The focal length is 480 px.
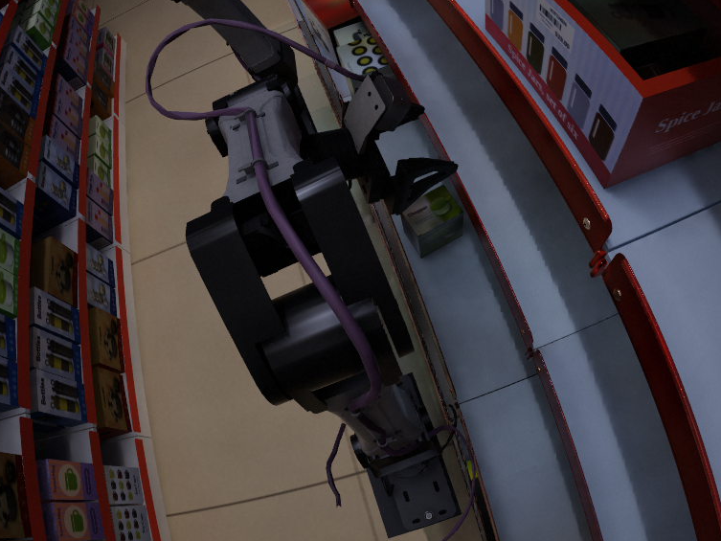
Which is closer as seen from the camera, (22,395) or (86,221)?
(22,395)

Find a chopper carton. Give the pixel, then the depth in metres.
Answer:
(444, 217), 0.992 metres

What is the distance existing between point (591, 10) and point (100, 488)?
168.0cm

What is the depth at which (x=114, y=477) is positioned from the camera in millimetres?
1427

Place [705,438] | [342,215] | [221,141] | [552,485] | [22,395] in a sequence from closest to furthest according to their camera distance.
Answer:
[342,215], [705,438], [221,141], [552,485], [22,395]

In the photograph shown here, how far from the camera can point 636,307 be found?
1.067ft

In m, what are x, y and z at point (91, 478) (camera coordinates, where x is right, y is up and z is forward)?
(-0.856, -0.683, 1.298)

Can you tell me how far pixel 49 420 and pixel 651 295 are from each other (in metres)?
1.619

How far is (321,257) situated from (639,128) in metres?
1.672

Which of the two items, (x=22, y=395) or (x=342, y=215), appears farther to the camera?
(x=22, y=395)

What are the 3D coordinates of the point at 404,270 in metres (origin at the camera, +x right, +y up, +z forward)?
(0.130, 0.000, 1.429)

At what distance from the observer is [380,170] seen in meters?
0.474

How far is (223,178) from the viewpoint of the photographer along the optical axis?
218.1 cm

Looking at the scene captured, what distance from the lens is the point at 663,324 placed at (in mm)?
323

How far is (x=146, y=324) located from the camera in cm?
195.3

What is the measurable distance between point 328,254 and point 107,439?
1.836 m

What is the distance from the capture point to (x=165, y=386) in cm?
182.7

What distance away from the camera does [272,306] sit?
25.3 centimetres
